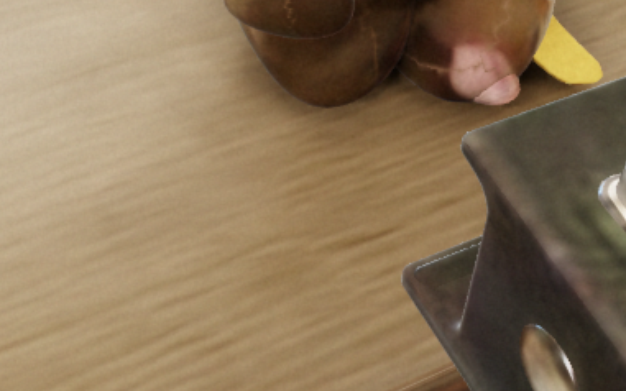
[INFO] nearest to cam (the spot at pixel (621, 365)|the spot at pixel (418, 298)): the spot at pixel (621, 365)
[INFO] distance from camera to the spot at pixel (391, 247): 20.2 centimetres
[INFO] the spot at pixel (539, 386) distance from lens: 9.8 centimetres
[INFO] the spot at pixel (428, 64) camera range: 21.8 centimetres
